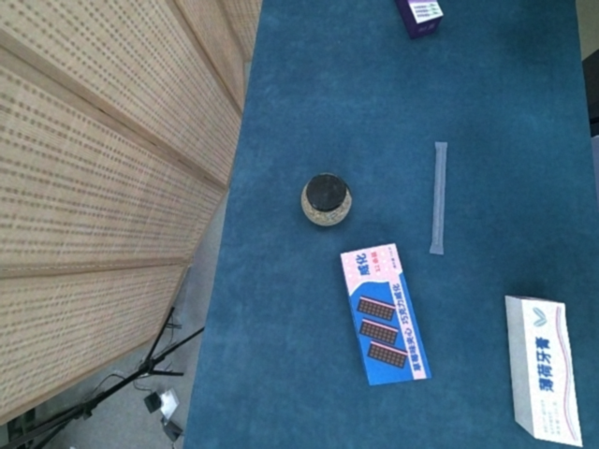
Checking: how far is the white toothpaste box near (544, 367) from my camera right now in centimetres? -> ~28.3 cm
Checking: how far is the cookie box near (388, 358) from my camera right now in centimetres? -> ~29.7 cm
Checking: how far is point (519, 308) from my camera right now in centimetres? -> ~30.2 cm
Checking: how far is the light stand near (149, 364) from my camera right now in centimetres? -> ~86.5 cm
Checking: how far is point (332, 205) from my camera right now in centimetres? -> ~30.2 cm
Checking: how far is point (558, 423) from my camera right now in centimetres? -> ~27.1 cm
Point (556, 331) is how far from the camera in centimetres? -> ~28.7 cm
